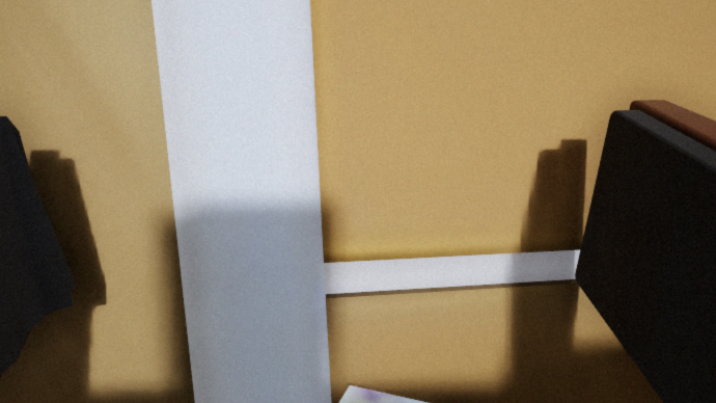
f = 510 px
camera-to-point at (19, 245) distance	61 millimeters
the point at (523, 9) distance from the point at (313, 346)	63 millimeters
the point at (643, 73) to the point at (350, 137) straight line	46 millimeters
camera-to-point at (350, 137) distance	78 millimeters
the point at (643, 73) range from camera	78 millimeters
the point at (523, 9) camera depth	75 millimeters
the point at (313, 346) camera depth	87 millimeters
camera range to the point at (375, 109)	77 millimeters
